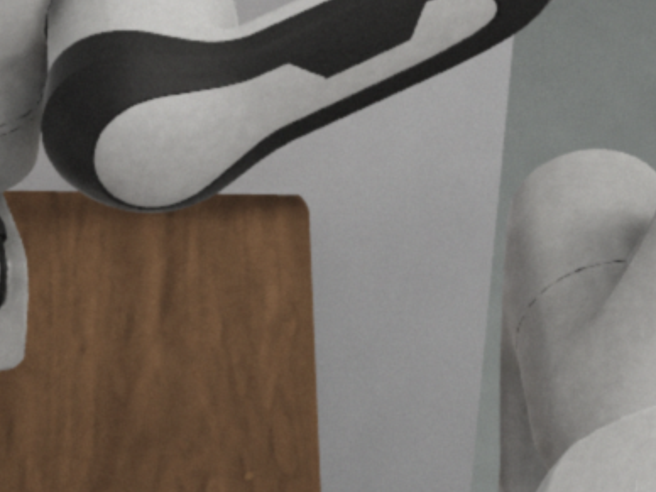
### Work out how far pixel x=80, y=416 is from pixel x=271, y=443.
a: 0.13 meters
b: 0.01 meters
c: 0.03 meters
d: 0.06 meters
a

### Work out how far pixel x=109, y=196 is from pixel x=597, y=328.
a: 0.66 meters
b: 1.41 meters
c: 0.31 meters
c

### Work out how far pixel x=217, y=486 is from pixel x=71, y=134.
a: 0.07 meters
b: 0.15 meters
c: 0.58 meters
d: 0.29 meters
c

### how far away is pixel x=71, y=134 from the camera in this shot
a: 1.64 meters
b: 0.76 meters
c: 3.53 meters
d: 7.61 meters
a

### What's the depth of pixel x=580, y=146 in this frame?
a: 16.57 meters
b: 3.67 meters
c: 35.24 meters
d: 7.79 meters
b

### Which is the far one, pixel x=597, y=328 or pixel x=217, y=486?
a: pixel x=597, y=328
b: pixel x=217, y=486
b

